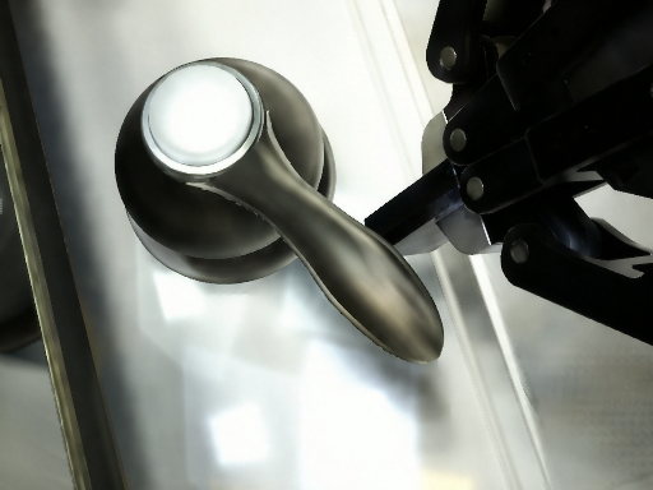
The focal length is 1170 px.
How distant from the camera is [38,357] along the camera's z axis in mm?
219

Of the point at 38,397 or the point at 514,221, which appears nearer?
the point at 38,397

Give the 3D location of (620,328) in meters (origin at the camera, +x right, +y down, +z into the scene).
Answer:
(0.060, 0.017, 0.238)

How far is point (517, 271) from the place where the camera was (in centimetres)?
25.9

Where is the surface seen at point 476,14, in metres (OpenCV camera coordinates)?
(0.034, -0.052, 0.265)

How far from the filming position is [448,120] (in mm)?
281

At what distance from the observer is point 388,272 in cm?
27.5

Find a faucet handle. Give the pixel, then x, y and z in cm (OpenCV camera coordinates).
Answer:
(246, 163), at (-2.0, -2.1, 29.9)

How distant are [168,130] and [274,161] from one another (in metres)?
0.028

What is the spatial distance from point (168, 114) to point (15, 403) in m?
0.120

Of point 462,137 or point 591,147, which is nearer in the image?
point 591,147

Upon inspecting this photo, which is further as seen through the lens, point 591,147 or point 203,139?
point 203,139

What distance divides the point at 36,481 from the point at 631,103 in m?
0.130

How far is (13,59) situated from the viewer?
362mm

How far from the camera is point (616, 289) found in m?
0.238

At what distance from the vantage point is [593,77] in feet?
0.791

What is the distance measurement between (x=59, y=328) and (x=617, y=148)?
0.532 ft

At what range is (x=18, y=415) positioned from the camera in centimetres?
19.4
